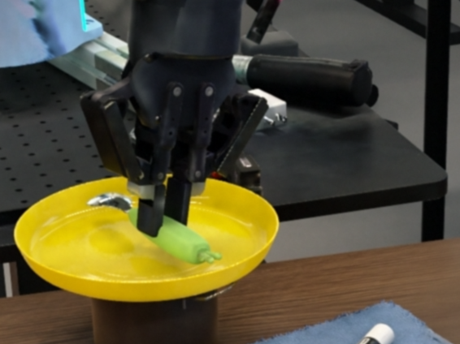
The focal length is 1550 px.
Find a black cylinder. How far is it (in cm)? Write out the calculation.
Position in the image: (258, 75)
Edge pixels: (301, 98), (303, 57)
Size in the image = √((303 − 301)² + (98 − 57)²) = 41 px
True size ≈ 3.8 cm
Distance = focal length × true size / size in the image = 1550 × 3.8 / 41 = 143.7 cm
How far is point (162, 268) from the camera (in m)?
1.048
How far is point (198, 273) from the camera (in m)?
1.038
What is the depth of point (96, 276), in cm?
104.6
